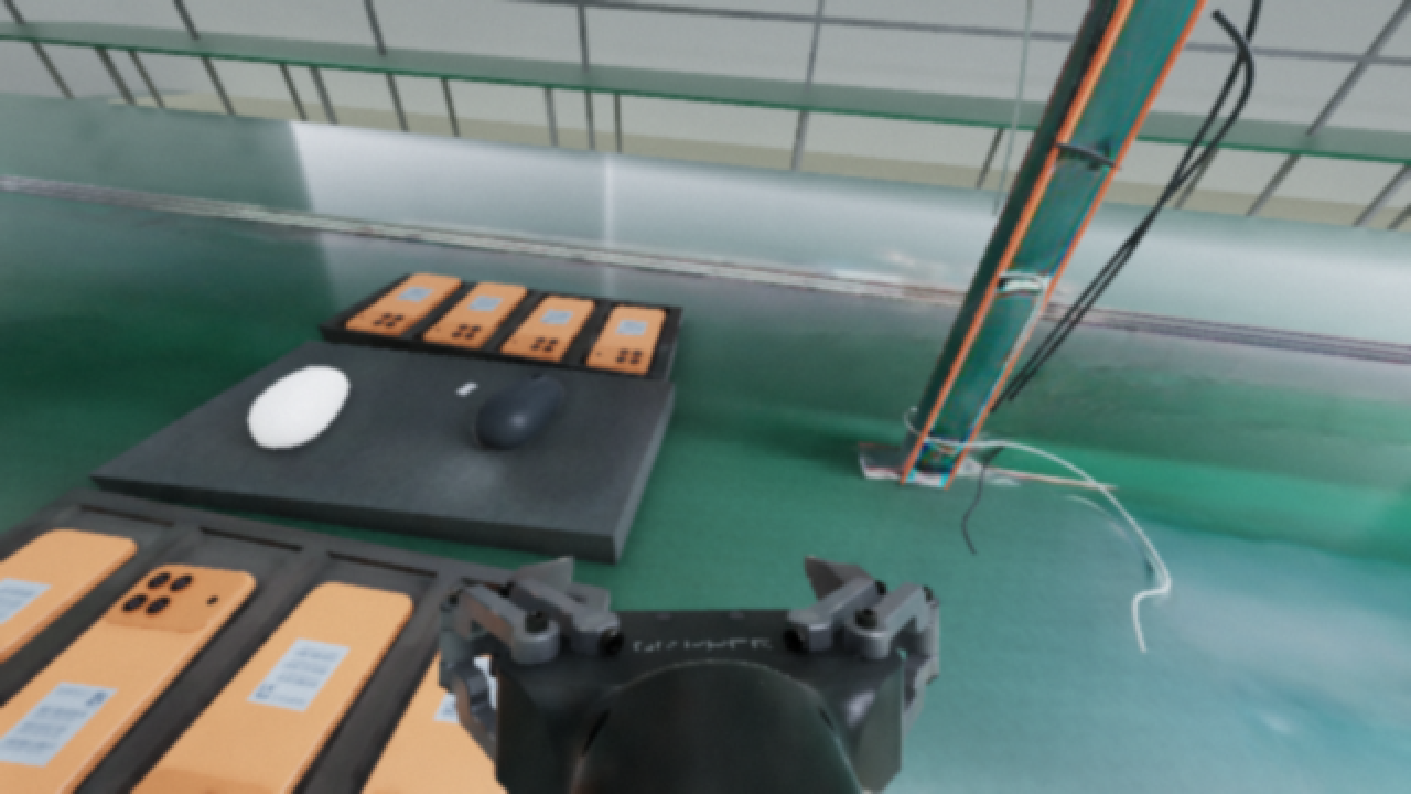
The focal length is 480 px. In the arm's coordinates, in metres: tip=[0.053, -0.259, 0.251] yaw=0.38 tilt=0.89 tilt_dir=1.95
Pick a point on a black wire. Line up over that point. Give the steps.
Black wire: at (1246, 60)
Where the gripper would land: (680, 695)
Offset right in the picture ≈ 0.314 m
Offset up in the picture ≈ 0.192 m
Picture right, in the arm's axes = (cos(yaw), sin(yaw)) = (cos(0.38), sin(0.38)) = (0.929, 0.371)
Picture up, in the arm's axes = (-sin(yaw), cos(yaw)) = (-0.371, 0.929)
Move = offset right × picture right + offset up × picture up = 0.314 × (0.929, 0.371) + 0.192 × (-0.371, 0.929) = (0.220, 0.295) m
Target = tip + move = (0.053, -0.259) + (0.220, 0.295) = (0.273, 0.036) m
Distance to move = √(0.220² + 0.295²) = 0.368 m
Lined up before moving (within 0.02 m)? 0.368 ≥ 0.02, so no
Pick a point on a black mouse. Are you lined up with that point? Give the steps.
Black mouse: at (516, 409)
Where the gripper would land: (680, 695)
Offset right in the picture ≈ -0.158 m
Offset up in the picture ≈ 0.220 m
Picture right, in the arm's axes = (cos(yaw), sin(yaw)) = (cos(0.38), sin(0.38)) = (0.929, 0.371)
Picture up, in the arm's axes = (-sin(yaw), cos(yaw)) = (-0.371, 0.929)
Move = offset right × picture right + offset up × picture up = -0.158 × (0.929, 0.371) + 0.220 × (-0.371, 0.929) = (-0.228, 0.146) m
Target = tip + move = (0.053, -0.259) + (-0.228, 0.146) = (-0.175, -0.113) m
Distance to move = √((-0.228)² + 0.146²) = 0.271 m
Lined up (within 0.02 m)? 0.271 ≥ 0.02, so no
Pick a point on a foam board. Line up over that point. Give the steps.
Foam board: at (508, 501)
Where the gripper would land: (680, 695)
Offset right in the picture ≈ -0.148 m
Offset up in the picture ≈ 0.137 m
Picture right, in the arm's axes = (cos(yaw), sin(yaw)) = (cos(0.38), sin(0.38)) = (0.929, 0.371)
Picture up, in the arm's axes = (-sin(yaw), cos(yaw)) = (-0.371, 0.929)
Move = offset right × picture right + offset up × picture up = -0.148 × (0.929, 0.371) + 0.137 × (-0.371, 0.929) = (-0.188, 0.072) m
Target = tip + move = (0.053, -0.259) + (-0.188, 0.072) = (-0.135, -0.187) m
Distance to move = √((-0.188)² + 0.072²) = 0.201 m
Lined up before moving (within 0.02 m)? 0.201 ≥ 0.02, so no
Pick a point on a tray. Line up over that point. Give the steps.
Tray: at (270, 550)
Where the gripper would land: (680, 695)
Offset right in the picture ≈ -0.331 m
Offset up in the picture ≈ 0.106 m
Picture right, in the arm's axes = (cos(yaw), sin(yaw)) = (cos(0.38), sin(0.38)) = (0.929, 0.371)
Picture up, in the arm's axes = (-sin(yaw), cos(yaw)) = (-0.371, 0.929)
Move = offset right × picture right + offset up × picture up = -0.331 × (0.929, 0.371) + 0.106 × (-0.371, 0.929) = (-0.347, -0.024) m
Target = tip + move = (0.053, -0.259) + (-0.347, -0.024) = (-0.294, -0.283) m
Distance to move = √((-0.347)² + (-0.024)²) = 0.348 m
Lined up before moving (within 0.02 m)? 0.348 ≥ 0.02, so no
